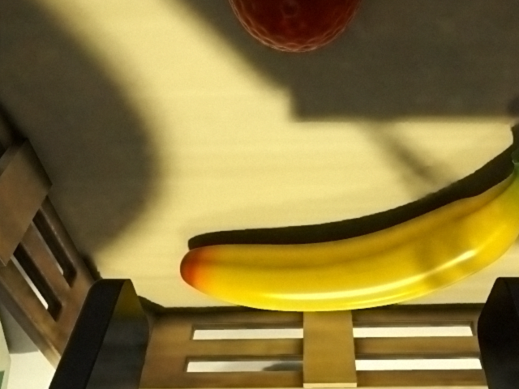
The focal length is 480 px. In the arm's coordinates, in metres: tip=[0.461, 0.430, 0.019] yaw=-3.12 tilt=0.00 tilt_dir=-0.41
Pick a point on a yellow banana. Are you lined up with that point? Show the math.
Yellow banana: pixel (494, 215)
Going straight down, the gripper lands at: (311, 45)
Error right in the image ≈ 0.080 m
Error up in the image ≈ -0.068 m
Image right, in the arm's axes = (cos(yaw), sin(yaw)) = (cos(-3.12), sin(-3.12)) = (-1.000, -0.022)
Image up, in the arm's axes = (-sin(yaw), cos(yaw)) = (0.022, -1.000)
Move = error right * image right + error up * image up = 0.080 * (-1.000, -0.022) + (-0.068) * (0.022, -1.000) = (-0.081, 0.066) m
Goal = tip + move = (0.461, 0.430) + (-0.081, 0.066) = (0.380, 0.496) m
Length of the move = sqrt((-0.081)^2 + 0.066^2) = 0.104 m
Lined up (within 0.02 m)? 0.104 >= 0.02, so no
